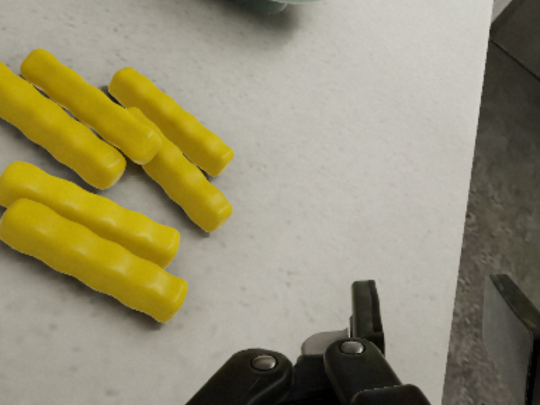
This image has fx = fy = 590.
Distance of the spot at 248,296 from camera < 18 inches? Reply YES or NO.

YES

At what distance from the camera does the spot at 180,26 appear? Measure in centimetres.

28.9 centimetres

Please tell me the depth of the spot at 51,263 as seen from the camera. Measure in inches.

6.4 inches

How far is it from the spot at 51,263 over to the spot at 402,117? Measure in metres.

0.248 metres

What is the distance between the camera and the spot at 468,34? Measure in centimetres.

56.5 centimetres

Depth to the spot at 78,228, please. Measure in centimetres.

16.5 centimetres

